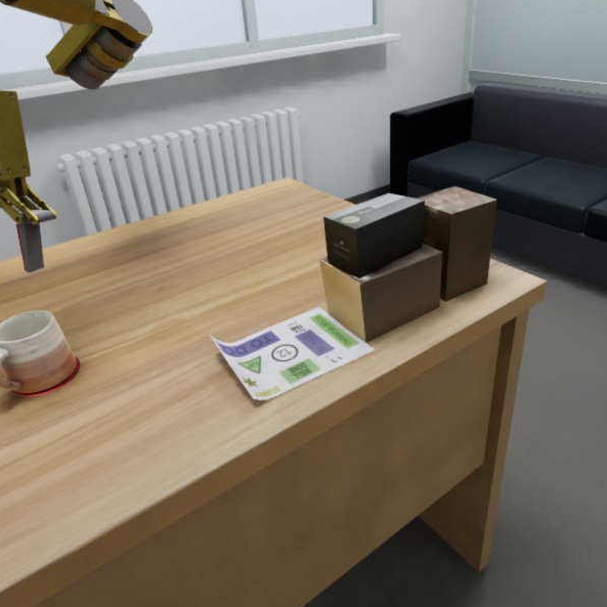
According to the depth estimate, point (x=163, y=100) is 218.0 cm from the camera.
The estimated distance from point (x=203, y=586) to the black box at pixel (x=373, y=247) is 49.2 cm.
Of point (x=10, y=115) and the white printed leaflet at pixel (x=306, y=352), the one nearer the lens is point (x=10, y=115).
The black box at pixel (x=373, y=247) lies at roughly 69.2 cm from the camera.
